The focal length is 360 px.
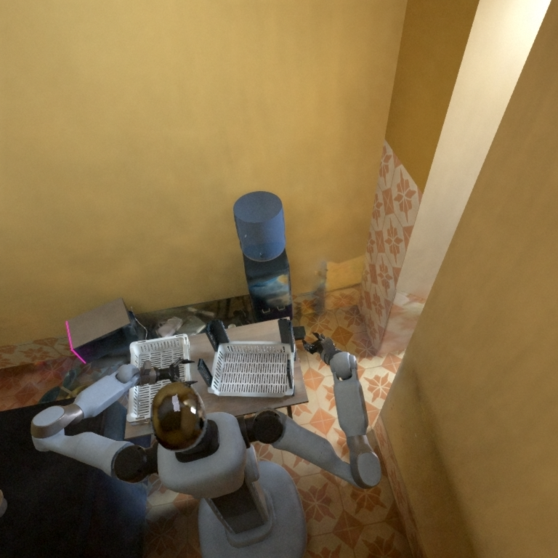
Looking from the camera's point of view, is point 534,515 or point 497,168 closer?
point 497,168

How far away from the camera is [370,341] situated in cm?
278.0

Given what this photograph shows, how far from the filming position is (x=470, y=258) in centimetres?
96.3

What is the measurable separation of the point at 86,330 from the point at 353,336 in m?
1.892

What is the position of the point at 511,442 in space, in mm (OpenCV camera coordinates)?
(593, 417, 914)

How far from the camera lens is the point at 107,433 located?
6.114 feet

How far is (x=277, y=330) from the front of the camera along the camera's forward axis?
2.046 m

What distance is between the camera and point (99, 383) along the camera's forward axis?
1.415 metres

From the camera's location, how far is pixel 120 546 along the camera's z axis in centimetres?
180.0

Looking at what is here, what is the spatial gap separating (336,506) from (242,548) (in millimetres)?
607

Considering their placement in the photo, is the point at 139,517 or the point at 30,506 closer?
the point at 30,506

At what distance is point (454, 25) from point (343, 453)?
7.374 feet

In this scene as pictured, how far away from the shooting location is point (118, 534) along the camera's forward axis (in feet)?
5.901

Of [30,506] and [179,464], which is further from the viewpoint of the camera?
[30,506]

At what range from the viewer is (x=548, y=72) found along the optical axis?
2.087 feet

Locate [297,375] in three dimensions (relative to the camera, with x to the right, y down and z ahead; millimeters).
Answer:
(96, 504, 1861)

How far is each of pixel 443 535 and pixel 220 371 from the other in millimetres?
1209
